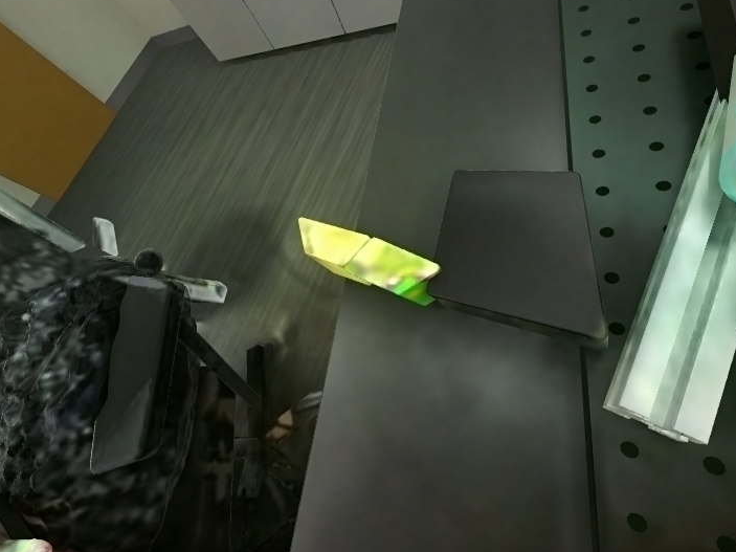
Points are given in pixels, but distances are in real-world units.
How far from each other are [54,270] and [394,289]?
609 millimetres

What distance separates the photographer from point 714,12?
156 mm

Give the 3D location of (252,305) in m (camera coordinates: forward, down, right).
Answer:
(1.307, 0.122, -0.476)

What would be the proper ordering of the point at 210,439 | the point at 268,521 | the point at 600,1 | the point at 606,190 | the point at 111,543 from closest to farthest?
the point at 606,190, the point at 600,1, the point at 111,543, the point at 210,439, the point at 268,521

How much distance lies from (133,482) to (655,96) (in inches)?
25.95

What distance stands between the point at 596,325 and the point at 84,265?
65.0cm

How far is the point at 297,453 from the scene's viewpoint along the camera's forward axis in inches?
39.27

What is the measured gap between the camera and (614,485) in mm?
129

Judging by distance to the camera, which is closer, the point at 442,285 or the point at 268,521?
the point at 442,285

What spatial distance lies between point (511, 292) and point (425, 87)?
21.4 centimetres

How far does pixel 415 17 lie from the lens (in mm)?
315

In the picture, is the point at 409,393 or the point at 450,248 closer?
the point at 450,248

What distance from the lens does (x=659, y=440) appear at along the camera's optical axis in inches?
5.07

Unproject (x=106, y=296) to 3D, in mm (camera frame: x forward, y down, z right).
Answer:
(493, 33, -408)

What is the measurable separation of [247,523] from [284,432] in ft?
0.828

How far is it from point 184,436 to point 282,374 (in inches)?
23.24

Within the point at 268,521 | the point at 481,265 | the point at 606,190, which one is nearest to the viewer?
the point at 481,265

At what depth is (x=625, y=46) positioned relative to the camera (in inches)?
7.91

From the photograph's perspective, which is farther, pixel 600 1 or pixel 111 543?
pixel 111 543

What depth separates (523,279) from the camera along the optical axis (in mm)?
141

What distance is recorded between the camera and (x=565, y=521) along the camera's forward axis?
139 millimetres

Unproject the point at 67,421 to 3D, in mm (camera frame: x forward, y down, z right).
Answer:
(407, 188, -388)

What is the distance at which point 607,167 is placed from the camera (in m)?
0.177
